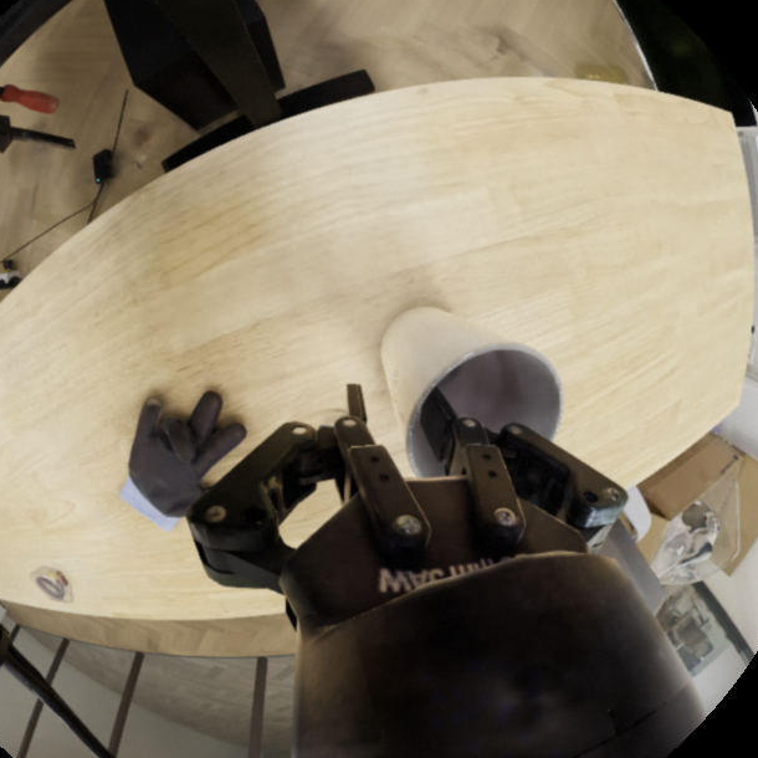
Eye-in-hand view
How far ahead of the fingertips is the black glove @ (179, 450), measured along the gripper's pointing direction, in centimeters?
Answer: 6.6 centimeters
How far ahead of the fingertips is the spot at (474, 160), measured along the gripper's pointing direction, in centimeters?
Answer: 10.0 centimeters
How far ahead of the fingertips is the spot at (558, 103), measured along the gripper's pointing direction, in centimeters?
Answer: 10.2 centimeters
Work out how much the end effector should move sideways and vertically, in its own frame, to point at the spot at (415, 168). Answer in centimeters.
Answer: 3.0 centimeters right, 13.8 centimeters up
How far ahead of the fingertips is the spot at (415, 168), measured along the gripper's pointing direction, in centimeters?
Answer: 9.9 centimeters
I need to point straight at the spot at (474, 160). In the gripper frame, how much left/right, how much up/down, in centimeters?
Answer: 7.7 centimeters right, 15.0 centimeters up
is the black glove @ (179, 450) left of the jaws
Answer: yes
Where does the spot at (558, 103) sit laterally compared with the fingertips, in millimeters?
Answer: 164 millimeters right
